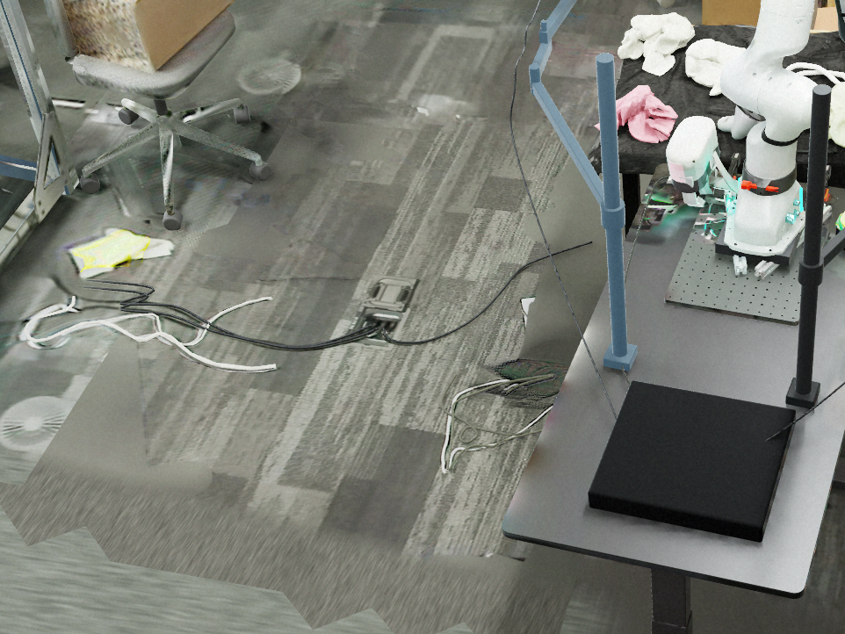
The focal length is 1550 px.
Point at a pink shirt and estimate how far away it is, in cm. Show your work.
Location: (625, 105)
Opposite edges: (633, 136), (654, 95)
Span in pixels = sqrt((654 - 633)^2 + (136 - 95)^2) = 46 px
Real span ≈ 11.7 cm
Depth = focal length * real span / span in pixels = 1550 * 11.7 / 46 = 394.2 cm
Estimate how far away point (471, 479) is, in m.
4.35
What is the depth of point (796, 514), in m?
3.04
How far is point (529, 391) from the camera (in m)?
4.58
